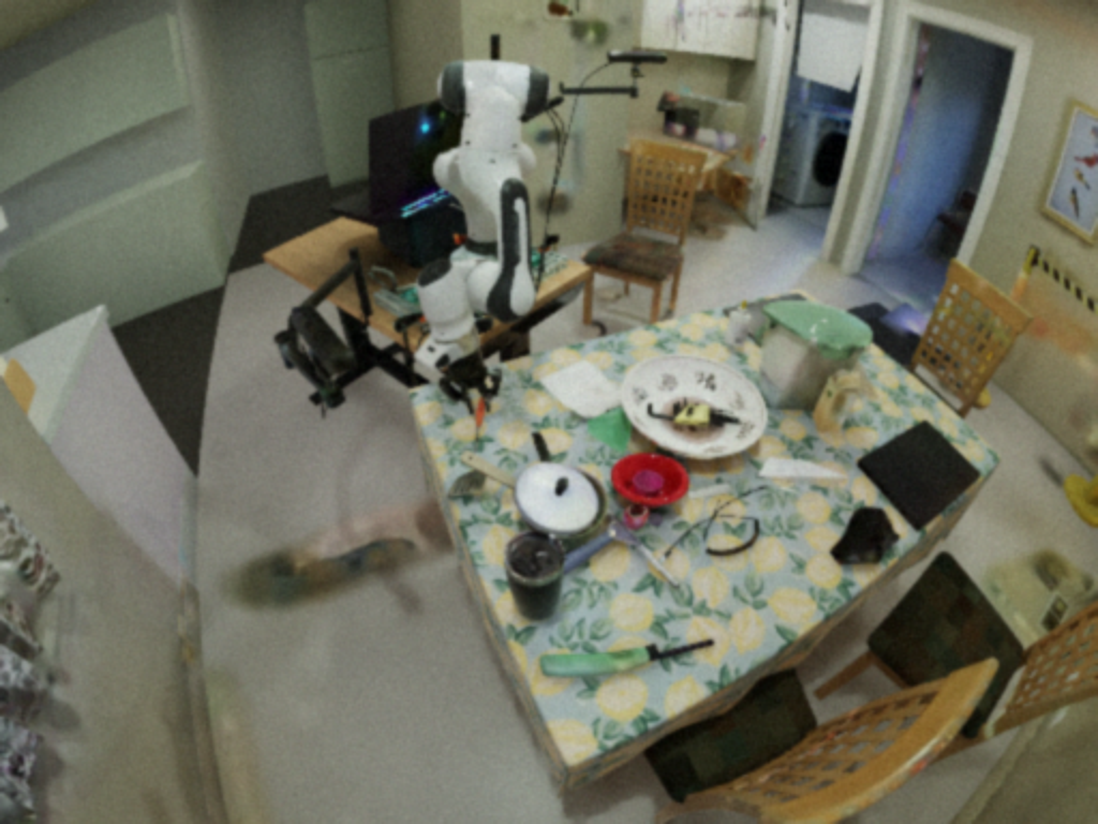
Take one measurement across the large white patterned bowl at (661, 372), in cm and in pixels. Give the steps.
Real span ≈ 33.0 cm
Opposite edges: (624, 378), (761, 433)
Span in pixels = √((761 − 624)² + (433 − 378)²) = 148 px
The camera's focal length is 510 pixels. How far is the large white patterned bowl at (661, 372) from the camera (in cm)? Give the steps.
Depth = focal length × real span ÷ span in pixels = 510 × 33.0 ÷ 148 = 113.7 cm
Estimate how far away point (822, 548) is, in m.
0.881
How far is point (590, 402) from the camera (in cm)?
116.9
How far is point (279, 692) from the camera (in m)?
1.299
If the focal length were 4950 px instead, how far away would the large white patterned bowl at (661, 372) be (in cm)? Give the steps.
Depth = focal length × real span ÷ span in pixels = 4950 × 33.0 ÷ 148 = 1103.7 cm
